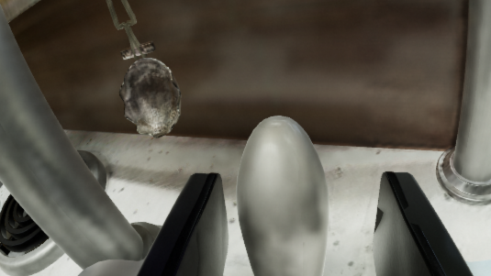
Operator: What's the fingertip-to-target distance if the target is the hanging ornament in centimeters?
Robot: 12 cm, roughly.
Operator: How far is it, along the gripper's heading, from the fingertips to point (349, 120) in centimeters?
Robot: Around 12 cm forward.
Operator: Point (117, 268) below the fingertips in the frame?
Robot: Yes.
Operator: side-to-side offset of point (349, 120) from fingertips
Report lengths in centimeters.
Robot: About 3 cm right, I think.
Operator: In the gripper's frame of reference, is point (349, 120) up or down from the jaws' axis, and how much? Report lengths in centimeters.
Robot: Shift 2 cm down.
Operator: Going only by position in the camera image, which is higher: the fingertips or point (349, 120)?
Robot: In the camera image, point (349, 120) appears higher than the fingertips.
